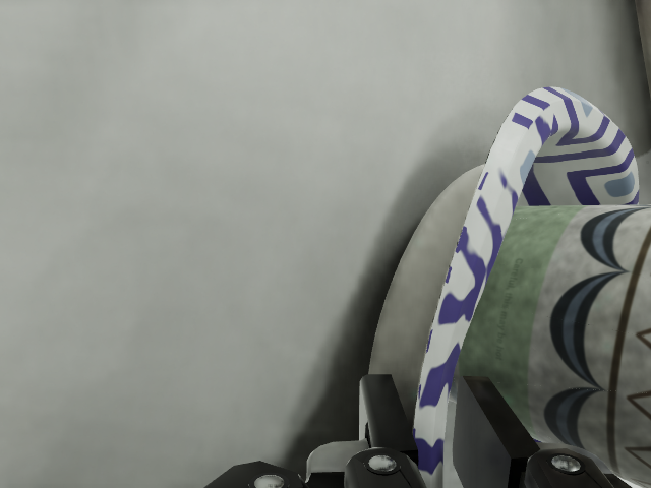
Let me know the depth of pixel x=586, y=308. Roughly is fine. 17 centimetres
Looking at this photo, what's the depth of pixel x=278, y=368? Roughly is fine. 16 centimetres
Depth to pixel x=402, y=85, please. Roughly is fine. 18 centimetres
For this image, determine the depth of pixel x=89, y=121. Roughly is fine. 11 centimetres
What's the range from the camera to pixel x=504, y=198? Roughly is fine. 15 centimetres
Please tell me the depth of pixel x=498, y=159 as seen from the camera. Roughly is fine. 16 centimetres
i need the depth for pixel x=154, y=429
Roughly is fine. 13 centimetres
